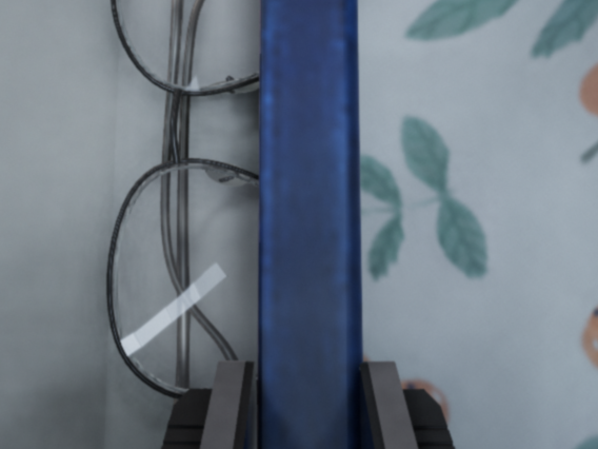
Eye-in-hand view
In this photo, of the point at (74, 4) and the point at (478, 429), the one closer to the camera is the point at (74, 4).
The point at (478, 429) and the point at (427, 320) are 36 mm apart.
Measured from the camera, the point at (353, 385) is 125 mm away.
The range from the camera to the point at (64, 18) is 164 mm.
